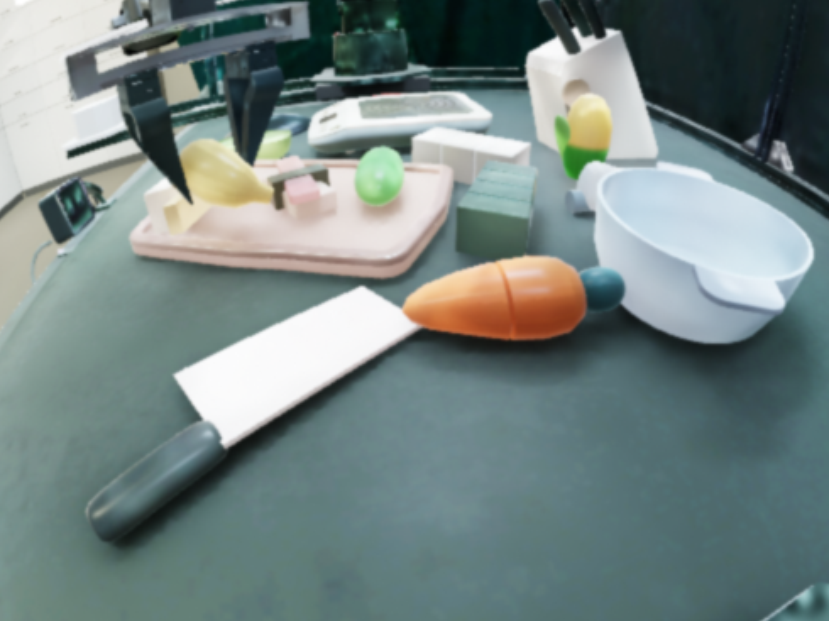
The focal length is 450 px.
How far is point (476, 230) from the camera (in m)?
0.247
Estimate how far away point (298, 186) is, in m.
0.263
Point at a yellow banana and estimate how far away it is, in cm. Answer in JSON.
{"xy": [203, 168], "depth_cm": 20.6}
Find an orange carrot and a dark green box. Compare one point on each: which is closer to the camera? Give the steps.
Orange carrot: at (557, 302), depth ≈ 18.0 cm
Dark green box: at (494, 193), depth ≈ 25.6 cm
Compare the depths: 18.0 < 25.6
Closer to the camera: orange carrot
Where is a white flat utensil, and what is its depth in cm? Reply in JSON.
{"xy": [313, 344], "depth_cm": 18.5}
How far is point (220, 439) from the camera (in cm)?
13.8
